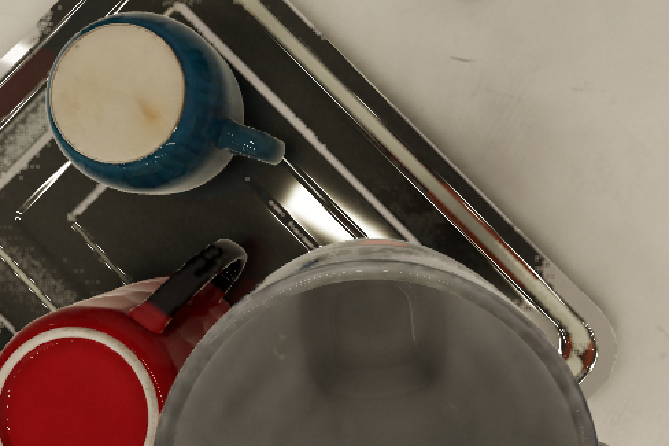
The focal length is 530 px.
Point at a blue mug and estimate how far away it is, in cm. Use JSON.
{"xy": [178, 133], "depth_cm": 23.4}
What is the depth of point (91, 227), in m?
0.299
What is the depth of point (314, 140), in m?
0.294
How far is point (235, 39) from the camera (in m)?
0.300
